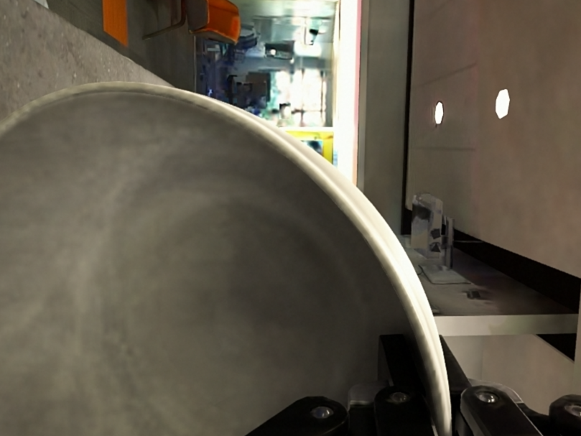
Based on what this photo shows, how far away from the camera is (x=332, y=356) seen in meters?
0.184

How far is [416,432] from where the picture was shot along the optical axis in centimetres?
10.5

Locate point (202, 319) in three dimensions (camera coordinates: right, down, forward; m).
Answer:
(-0.034, 0.040, 0.205)

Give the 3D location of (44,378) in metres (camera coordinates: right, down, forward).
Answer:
(-0.096, 0.063, 0.207)

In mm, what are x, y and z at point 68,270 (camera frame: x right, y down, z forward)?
(-87, 21, 208)

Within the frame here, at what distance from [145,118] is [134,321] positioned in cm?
9.5

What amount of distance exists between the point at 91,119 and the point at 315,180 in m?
0.082

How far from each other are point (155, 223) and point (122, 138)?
0.135 feet

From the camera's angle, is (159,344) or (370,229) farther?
(159,344)

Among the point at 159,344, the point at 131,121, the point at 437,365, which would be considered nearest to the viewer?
the point at 437,365

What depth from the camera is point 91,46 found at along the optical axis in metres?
0.472

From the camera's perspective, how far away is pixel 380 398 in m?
0.119

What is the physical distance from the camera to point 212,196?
7.53 inches

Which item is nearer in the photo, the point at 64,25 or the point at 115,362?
the point at 115,362

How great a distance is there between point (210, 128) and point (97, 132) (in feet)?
0.117

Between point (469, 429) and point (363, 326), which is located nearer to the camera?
point (469, 429)

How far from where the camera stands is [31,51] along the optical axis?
355 mm

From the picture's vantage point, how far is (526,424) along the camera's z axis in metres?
0.107

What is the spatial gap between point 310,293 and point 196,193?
5.6cm

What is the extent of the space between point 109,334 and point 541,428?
0.168 m

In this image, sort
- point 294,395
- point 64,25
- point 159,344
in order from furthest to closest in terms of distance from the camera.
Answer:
point 64,25
point 159,344
point 294,395

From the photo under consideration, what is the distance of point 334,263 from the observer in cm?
17.6

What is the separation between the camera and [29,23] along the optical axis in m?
0.352
